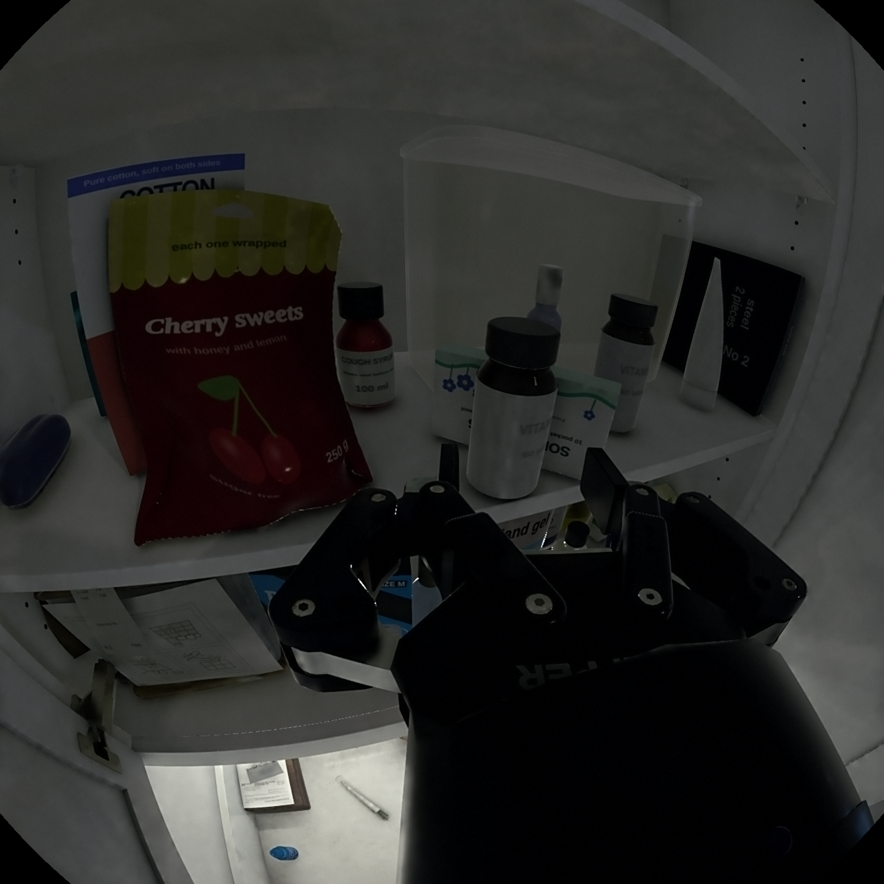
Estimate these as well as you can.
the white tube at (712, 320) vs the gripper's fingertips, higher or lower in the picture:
higher
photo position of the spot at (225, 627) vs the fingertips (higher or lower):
lower
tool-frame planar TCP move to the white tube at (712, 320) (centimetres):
right 23.2; up 6.1
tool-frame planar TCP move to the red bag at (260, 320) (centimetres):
left 14.6; up 5.8
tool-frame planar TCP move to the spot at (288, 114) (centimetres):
left 18.8; up 25.8
